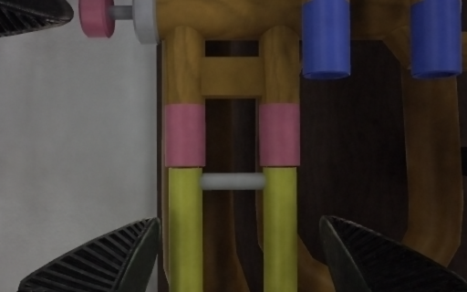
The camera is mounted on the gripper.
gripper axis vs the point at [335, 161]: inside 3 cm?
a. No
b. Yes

a

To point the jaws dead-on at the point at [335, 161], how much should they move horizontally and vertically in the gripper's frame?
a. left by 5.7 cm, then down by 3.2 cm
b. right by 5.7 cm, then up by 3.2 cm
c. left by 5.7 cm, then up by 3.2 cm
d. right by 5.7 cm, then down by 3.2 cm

d

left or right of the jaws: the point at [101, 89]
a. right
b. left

b

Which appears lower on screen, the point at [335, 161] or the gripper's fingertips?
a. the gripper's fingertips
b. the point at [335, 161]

a

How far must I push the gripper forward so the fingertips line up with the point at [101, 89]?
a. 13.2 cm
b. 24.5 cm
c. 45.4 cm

a

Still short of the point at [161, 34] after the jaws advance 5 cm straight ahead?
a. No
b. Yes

a

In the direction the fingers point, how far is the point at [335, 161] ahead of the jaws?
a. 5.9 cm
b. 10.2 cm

b

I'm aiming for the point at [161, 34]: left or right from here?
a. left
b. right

a

